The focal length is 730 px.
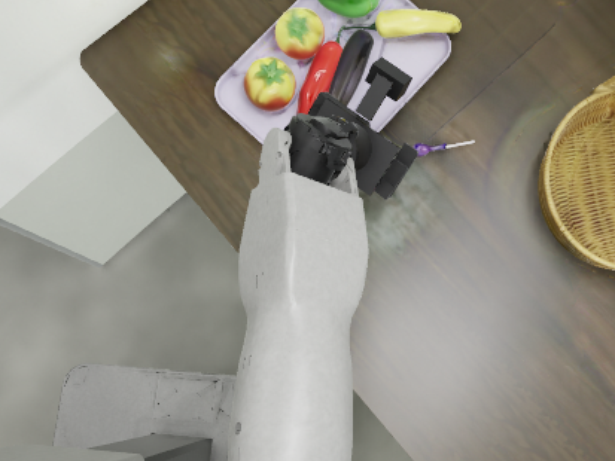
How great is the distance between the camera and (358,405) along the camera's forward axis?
168.3cm

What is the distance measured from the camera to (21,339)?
1783 millimetres

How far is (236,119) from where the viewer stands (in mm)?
1050

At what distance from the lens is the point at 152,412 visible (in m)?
1.476

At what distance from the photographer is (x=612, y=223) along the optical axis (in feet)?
3.209

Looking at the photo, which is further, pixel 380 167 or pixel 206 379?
pixel 206 379

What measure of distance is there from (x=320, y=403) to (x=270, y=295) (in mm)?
105

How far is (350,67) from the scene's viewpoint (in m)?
1.027

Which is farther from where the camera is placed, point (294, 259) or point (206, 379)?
point (206, 379)

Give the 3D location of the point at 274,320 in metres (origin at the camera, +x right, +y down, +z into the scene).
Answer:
(-0.027, 0.077, 0.627)

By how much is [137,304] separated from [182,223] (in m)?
0.217

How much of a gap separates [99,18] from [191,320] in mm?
865

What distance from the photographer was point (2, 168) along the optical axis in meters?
1.196

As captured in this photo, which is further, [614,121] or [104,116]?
[104,116]

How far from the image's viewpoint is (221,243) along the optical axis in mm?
1791

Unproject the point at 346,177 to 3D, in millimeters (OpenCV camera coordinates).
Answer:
(39, -53, 731)

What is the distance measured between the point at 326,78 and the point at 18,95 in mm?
435
